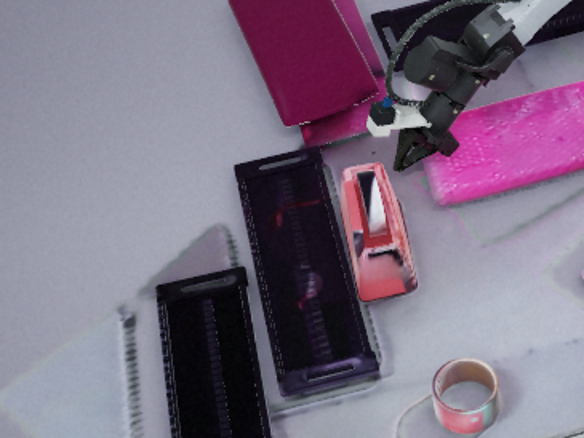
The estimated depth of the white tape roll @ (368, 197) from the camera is 2.0 metres.
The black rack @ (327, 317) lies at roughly 2.0 metres from the camera.
